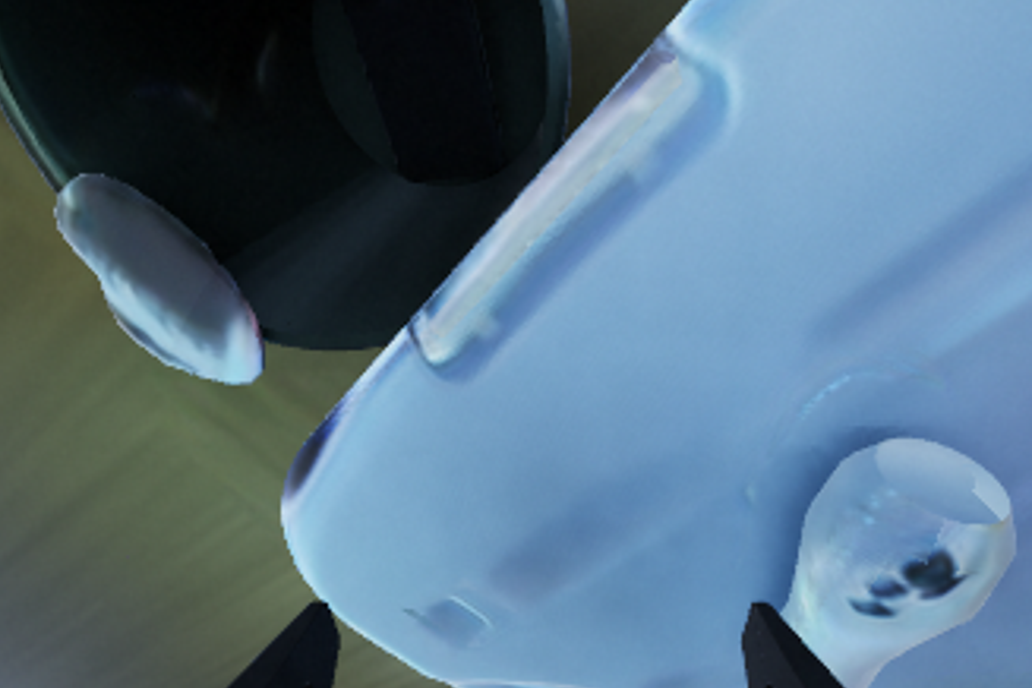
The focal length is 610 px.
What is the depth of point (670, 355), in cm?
19.8
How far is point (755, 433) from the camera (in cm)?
20.8
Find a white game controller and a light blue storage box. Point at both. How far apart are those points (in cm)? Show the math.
White game controller: pixel (913, 516), depth ≈ 16.6 cm
Light blue storage box: pixel (553, 181), depth ≈ 17.5 cm
Offset across the image ≈ 13.5 cm
Depth offset = 17.5 − 16.6 = 0.9 cm
Total distance = √(offset across the image² + depth offset²) = √(13.5² + 0.9²) = 13.5 cm
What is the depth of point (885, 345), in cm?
18.7
